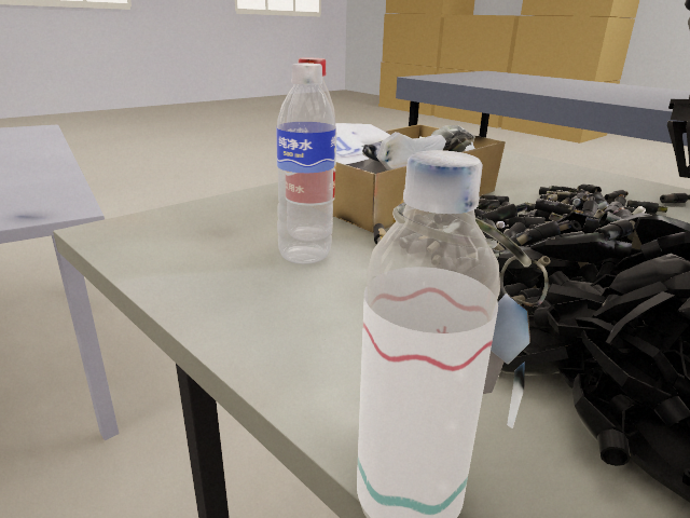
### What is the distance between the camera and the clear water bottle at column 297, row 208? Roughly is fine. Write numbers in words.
fifty-seven centimetres

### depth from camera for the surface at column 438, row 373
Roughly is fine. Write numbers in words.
twenty-two centimetres

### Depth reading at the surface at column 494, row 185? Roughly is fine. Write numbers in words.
eighty-eight centimetres

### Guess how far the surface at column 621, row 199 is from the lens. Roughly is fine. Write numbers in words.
eighty centimetres

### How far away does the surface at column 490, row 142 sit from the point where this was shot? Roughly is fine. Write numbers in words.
eighty-six centimetres

